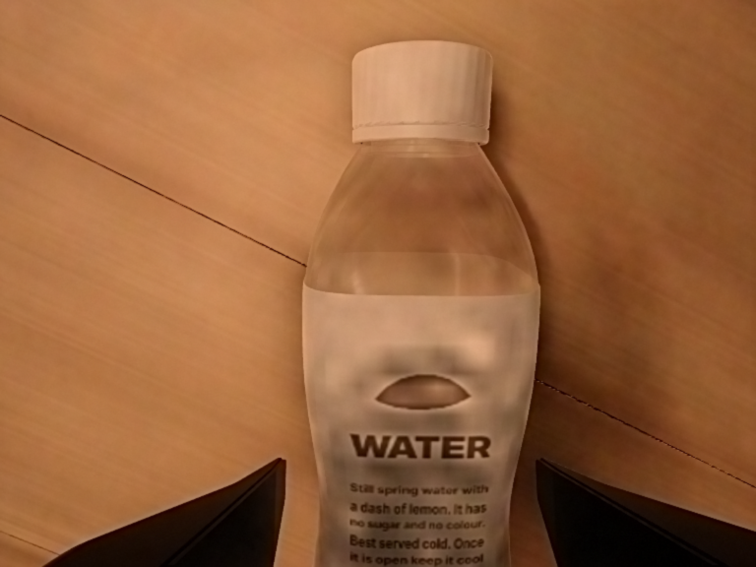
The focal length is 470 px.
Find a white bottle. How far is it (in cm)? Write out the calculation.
Pixel: (440, 226)
Endpoints: (303, 353), (536, 353)
Size in the image = 536 - 303 = 233 px
Physical size: about 5.3 cm
Depth = focal length * physical size / size in the image = 470 * 5.3 / 233 = 10.7 cm
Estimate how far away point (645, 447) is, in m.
0.170
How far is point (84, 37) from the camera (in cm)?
13.9
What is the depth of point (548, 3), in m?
0.137
